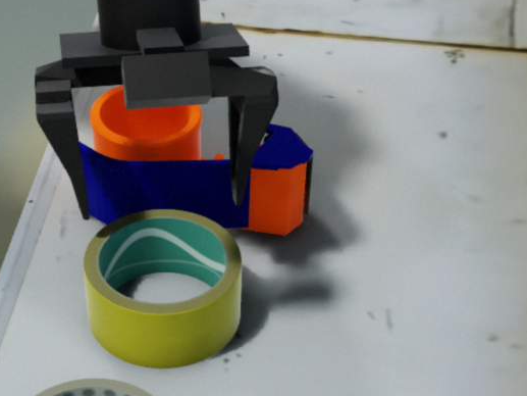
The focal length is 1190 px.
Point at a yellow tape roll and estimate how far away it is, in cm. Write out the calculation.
Position in the image: (123, 324)
Opposite edges: (84, 288), (241, 288)
Size in pixels = 241 − 84 = 157 px
Actual size ≈ 9.2 cm
Depth = focal length × actual size ÷ size in pixels = 1190 × 9.2 ÷ 157 = 69.7 cm
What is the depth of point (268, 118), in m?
0.676
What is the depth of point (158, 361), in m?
0.701
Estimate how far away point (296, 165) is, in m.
0.759
